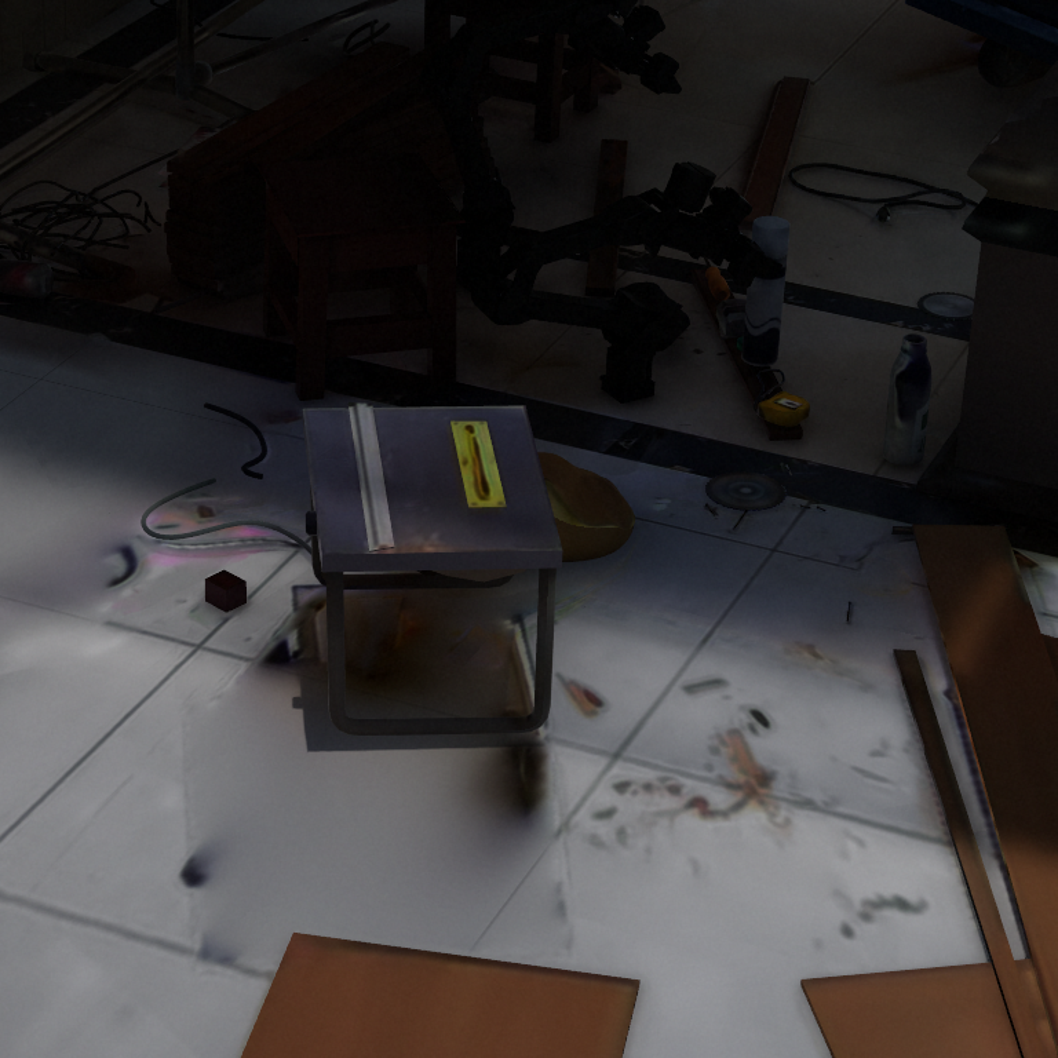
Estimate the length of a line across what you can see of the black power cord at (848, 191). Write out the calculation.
Real size ≈ 29.0 cm
Edges: (789, 180), (947, 209)
Apparent size = √((947 − 789)² + (209 − 180)²) = 161 px
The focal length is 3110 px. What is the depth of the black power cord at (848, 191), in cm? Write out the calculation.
Depth = focal length × real size ÷ apparent size = 3110 × 29.0 ÷ 161 = 560.2 cm
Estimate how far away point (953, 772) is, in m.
3.94
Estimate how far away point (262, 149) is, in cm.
520.1
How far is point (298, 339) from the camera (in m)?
4.78
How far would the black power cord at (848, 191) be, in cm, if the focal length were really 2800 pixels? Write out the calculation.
Depth = focal length × real size ÷ apparent size = 2800 × 29.0 ÷ 161 = 504.3 cm
